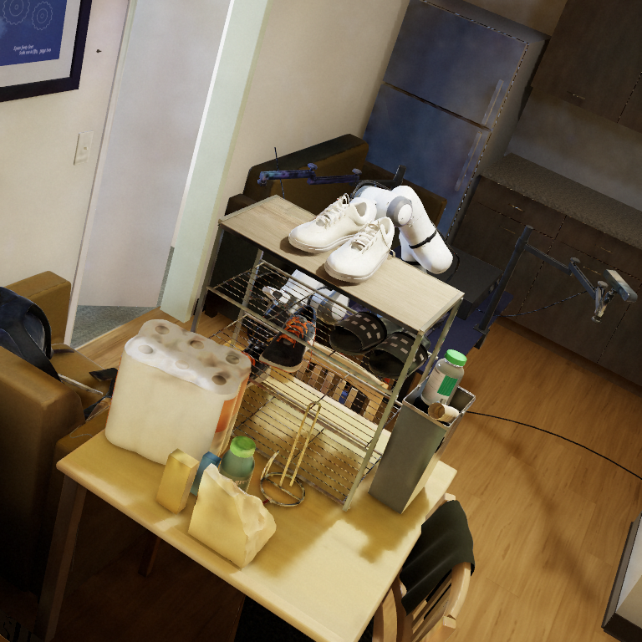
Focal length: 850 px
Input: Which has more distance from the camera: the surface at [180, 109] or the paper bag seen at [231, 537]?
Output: The surface at [180, 109].
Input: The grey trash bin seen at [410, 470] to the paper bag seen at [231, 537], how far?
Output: Approx. 1.8 feet.
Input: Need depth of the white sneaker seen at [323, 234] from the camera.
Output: Approx. 7.4 feet.
